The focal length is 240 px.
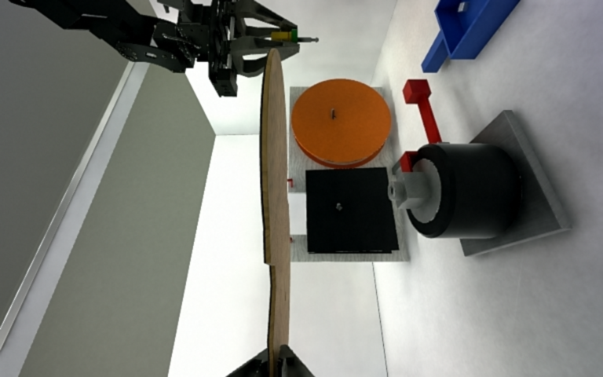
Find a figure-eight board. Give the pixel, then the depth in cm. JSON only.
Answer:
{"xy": [268, 111], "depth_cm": 9.4}

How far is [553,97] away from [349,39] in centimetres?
43.4

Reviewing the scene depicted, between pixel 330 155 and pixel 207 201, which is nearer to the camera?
pixel 330 155

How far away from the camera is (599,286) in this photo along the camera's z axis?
0.145 m

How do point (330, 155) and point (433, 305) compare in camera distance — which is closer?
point (433, 305)

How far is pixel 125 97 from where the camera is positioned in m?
0.432

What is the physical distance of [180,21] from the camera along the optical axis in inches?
11.04

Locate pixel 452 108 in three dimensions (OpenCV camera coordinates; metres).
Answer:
(0.181, -0.095, 0.285)

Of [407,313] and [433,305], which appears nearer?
[433,305]

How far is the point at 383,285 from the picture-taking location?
519mm

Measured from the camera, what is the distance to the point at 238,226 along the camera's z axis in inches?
25.30

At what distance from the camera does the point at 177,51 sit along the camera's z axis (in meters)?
0.318

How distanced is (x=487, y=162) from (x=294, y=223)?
19.69 inches

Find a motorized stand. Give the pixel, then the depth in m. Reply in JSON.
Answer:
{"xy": [444, 192], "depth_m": 0.192}

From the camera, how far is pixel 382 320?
1.719 feet

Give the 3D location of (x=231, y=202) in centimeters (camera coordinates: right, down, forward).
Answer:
(-19.9, 3.9, 67.5)

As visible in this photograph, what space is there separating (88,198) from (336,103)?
44.3 cm

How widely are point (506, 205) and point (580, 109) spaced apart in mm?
74

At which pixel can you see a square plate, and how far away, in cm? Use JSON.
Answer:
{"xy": [374, 210], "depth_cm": 38.4}

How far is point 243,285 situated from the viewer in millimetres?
576

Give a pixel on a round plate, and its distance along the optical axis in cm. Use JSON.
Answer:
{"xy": [349, 101], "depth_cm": 46.6}
